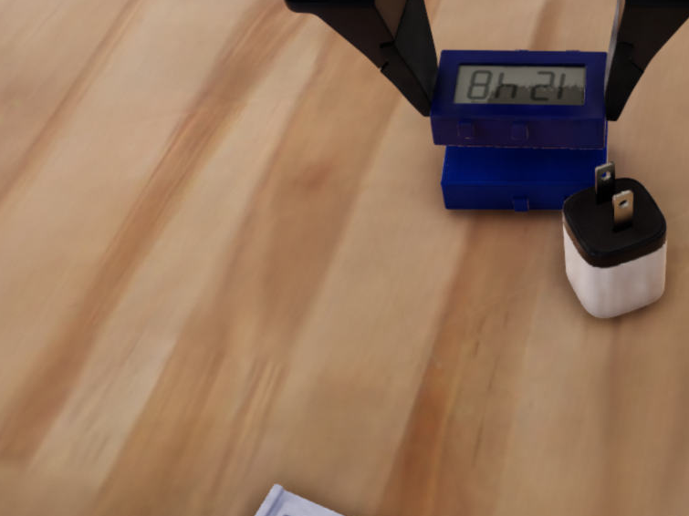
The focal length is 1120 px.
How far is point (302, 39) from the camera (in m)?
0.48
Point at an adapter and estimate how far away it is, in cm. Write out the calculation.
Position in the image: (596, 229)
Opposite edges: (564, 242), (666, 236)
Size in the image = sqrt((666 - 564)**2 + (242 - 236)**2) = 102 px
Physical size ~ 3.4 cm
Distance = focal length * physical size / size in the image = 1120 * 3.4 / 102 = 37.3 cm
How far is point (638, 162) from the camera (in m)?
0.41
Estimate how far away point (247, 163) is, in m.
0.43
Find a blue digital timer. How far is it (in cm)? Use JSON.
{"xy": [492, 99], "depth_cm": 37.6}
